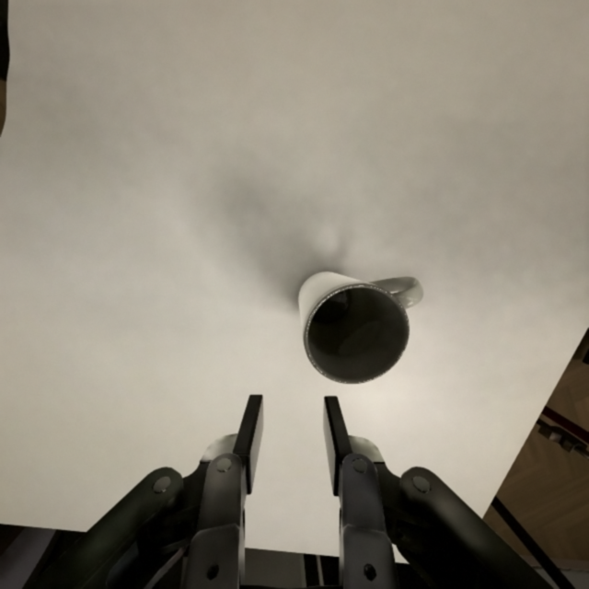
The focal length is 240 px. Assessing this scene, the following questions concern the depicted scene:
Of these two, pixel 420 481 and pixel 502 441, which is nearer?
pixel 420 481

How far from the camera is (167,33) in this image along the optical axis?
23.7 centimetres

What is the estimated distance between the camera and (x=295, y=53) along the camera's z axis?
0.818 feet

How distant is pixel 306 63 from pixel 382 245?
0.700 feet

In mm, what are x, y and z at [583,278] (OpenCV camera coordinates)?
(408, -23, 336)

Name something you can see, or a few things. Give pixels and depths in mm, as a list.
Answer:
- white cup (358, 345): 240 mm

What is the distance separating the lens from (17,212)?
0.262 m

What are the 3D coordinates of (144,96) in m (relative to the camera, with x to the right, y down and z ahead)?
(-0.156, -0.206, 0.247)

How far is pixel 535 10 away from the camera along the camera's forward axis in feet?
0.846

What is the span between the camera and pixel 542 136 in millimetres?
288

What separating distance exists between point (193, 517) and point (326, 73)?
36.3 cm

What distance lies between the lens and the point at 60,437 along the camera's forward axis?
0.327 meters

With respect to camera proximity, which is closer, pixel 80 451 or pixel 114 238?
pixel 114 238

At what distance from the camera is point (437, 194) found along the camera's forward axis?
0.964 feet

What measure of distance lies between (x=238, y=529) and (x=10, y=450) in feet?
1.580

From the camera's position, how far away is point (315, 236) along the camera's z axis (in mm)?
293

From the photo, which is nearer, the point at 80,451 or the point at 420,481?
the point at 420,481
